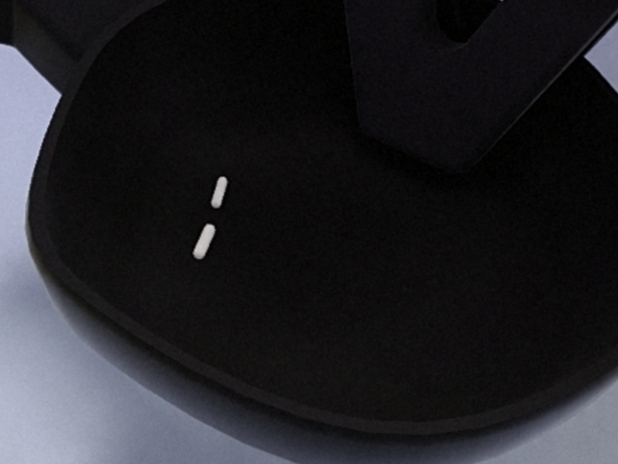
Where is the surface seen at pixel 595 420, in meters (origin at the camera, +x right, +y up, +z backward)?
(0.046, -0.030, -0.248)

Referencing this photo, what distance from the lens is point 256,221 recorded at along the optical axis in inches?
7.17

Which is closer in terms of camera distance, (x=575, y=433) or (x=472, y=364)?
(x=472, y=364)

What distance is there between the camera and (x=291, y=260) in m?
0.179

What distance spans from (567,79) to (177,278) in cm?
5.2

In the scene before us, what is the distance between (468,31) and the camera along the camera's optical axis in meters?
0.188

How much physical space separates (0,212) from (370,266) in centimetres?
10.4

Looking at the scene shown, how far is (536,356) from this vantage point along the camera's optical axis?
0.167 metres

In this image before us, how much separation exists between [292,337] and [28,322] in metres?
0.090

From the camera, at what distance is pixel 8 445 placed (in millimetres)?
232

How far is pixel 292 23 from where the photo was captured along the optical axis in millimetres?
191

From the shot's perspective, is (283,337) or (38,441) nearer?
(283,337)

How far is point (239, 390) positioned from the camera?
0.464 ft

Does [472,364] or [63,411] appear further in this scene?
[63,411]

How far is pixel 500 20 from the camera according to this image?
0.172 meters

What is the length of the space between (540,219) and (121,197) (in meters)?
0.050

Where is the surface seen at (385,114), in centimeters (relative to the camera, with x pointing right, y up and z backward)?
(0.9, 1.4, -18.5)

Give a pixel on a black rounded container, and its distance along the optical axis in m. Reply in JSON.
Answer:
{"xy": [314, 357], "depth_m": 0.168}
